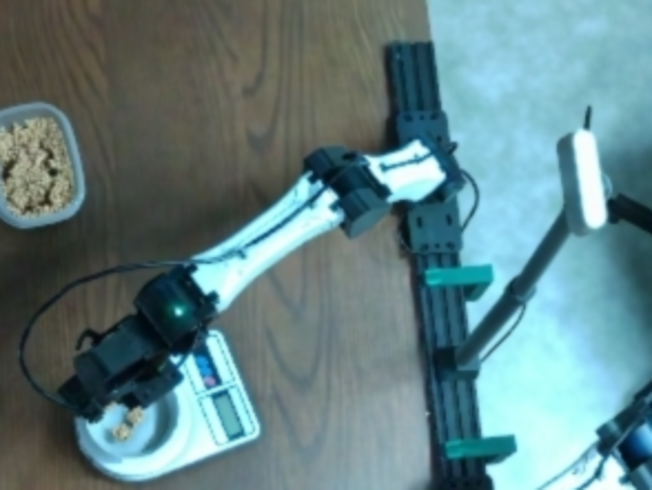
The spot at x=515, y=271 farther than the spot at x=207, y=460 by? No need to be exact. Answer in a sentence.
The front-to-back separation from the spot at x=207, y=460 back to the spot at x=515, y=271 is 0.9 meters.

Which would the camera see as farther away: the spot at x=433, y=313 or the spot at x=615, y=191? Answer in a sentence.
Of the spot at x=433, y=313 and the spot at x=615, y=191, the camera is farther from the spot at x=615, y=191.

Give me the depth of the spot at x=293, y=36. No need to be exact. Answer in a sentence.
Seen from the camera, the spot at x=293, y=36 lies at a depth of 2.5 meters.

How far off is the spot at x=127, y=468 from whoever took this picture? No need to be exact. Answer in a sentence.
The camera sees the spot at x=127, y=468 at a depth of 2.3 meters.

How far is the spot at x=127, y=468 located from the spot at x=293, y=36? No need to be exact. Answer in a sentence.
The vector from the spot at x=127, y=468 to the spot at x=293, y=36 has a length of 0.6 meters.

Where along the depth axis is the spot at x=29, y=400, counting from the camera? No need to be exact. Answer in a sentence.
The distance between the lens and the spot at x=29, y=400 is 2.4 meters.

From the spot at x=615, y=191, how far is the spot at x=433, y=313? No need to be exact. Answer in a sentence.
In the real scene, the spot at x=615, y=191 and the spot at x=433, y=313 are separated by 1.0 meters, point to point.

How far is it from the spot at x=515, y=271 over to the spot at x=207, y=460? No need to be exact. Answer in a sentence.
The actual distance between the spot at x=515, y=271 and the spot at x=207, y=460 is close to 1.0 meters.

